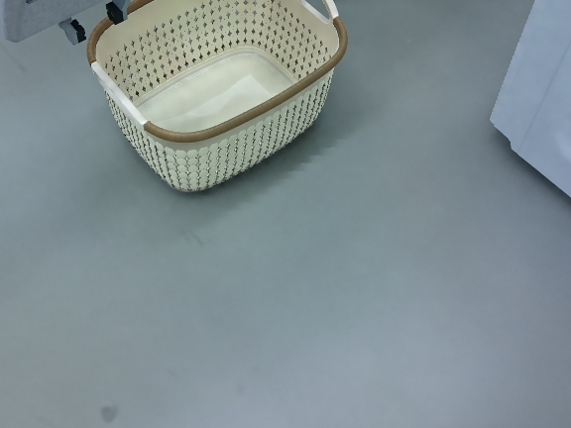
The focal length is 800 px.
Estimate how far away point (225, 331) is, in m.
0.93
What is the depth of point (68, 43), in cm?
117.1
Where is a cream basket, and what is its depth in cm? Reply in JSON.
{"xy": [222, 115], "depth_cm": 108.5}
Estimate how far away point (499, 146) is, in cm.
107.3
